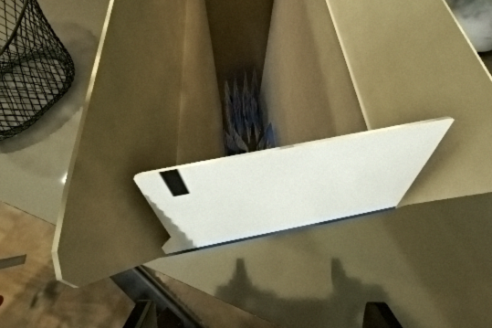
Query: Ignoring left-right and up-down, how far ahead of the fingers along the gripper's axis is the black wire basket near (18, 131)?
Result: 19.0 centimetres
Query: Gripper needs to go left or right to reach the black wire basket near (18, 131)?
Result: left
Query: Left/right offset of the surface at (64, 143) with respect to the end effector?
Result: left 24.0 centimetres
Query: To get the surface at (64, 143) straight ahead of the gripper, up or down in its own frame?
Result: up
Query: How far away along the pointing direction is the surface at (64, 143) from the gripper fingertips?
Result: 18.6 centimetres
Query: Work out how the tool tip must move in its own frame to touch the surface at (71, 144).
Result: left 23.1 centimetres, then up 3.4 centimetres, then forward 18.5 centimetres
